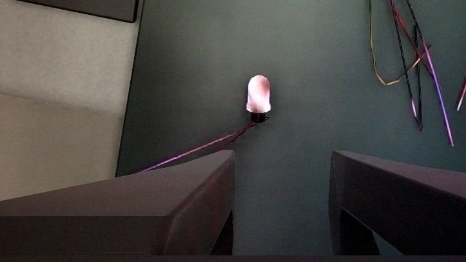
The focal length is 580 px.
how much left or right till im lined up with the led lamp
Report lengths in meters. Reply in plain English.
I need to move sideways to line up with the led lamp, and the move is 0.003 meters left.
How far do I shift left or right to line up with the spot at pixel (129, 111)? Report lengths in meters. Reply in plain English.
The left/right displacement of the spot at pixel (129, 111) relative to the tool tip is 0.042 meters left.
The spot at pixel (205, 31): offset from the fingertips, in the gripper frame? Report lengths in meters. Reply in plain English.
Using the gripper's own axes, the move from the fingertips to the spot at pixel (205, 31) is 0.019 meters left, 0.019 meters up and 0.051 meters forward.
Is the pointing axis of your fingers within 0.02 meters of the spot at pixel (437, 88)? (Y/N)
N.
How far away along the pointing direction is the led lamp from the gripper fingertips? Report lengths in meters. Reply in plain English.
The remaining forward travel before the fingers are even with the led lamp is 0.044 meters.
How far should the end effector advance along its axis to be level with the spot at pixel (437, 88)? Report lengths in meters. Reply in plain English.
Only counting the approach direction, the spot at pixel (437, 88) is forward of the fingertip plane by 0.049 meters.
